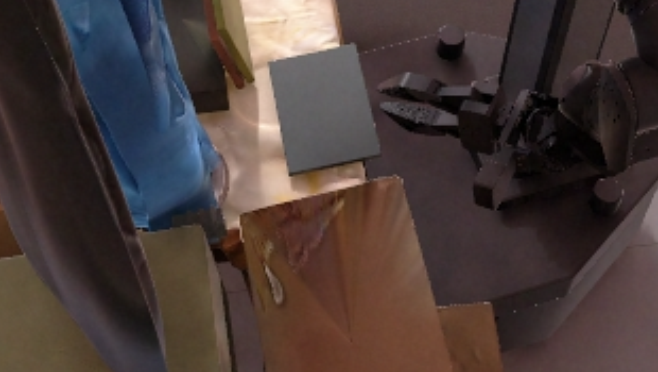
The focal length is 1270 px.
Is distance camera to the point at <548, 203> smaller than 330 cm? Answer: yes
the green book at <230, 7> further than 100 cm from cam Answer: yes
Along the viewing direction, how far away is the point at <340, 260>, in cm? No need to be exact. Answer: about 150 cm
